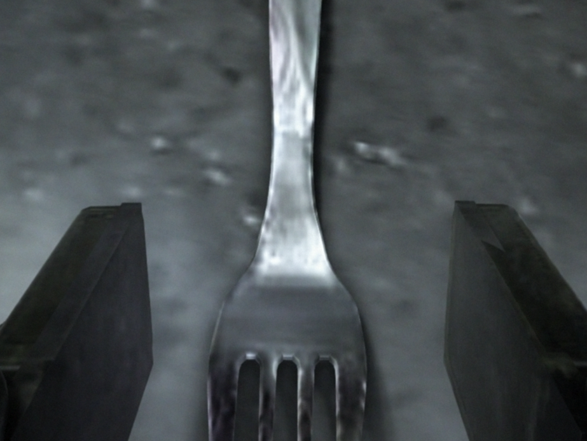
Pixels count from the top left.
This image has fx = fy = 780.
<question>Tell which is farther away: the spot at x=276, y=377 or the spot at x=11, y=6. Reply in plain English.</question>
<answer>That would be the spot at x=11, y=6.</answer>
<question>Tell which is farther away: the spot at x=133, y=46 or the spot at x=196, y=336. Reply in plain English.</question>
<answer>That would be the spot at x=133, y=46.</answer>
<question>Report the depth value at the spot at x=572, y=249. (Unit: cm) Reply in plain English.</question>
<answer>13.8 cm from the camera.</answer>
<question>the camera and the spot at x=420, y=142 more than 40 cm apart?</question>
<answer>No</answer>
